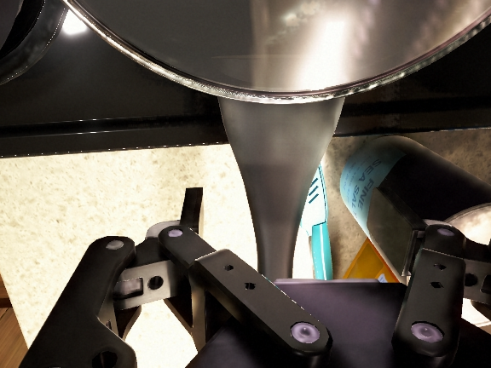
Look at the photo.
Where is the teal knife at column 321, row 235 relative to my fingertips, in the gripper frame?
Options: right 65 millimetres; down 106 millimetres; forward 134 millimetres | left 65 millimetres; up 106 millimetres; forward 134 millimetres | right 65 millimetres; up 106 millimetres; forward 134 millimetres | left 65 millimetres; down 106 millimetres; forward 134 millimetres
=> right 65 millimetres; down 106 millimetres; forward 134 millimetres
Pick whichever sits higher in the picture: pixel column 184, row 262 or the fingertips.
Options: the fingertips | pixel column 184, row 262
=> the fingertips
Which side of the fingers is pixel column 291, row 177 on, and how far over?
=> Right 9 millimetres.
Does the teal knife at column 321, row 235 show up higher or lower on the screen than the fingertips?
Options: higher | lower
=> lower
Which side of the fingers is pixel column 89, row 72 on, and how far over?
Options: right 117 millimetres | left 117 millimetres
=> left 117 millimetres
